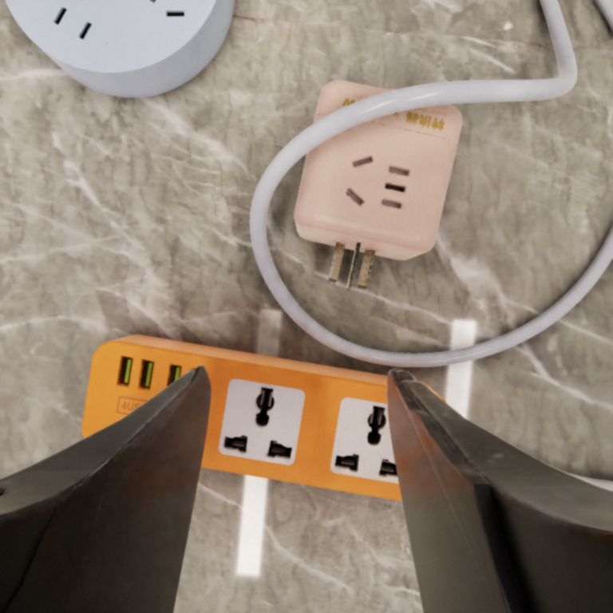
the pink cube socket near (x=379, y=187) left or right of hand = right
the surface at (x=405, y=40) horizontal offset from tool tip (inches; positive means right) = +2.1
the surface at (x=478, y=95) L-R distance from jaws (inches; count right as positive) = +2.3
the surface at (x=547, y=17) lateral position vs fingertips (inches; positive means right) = +4.7
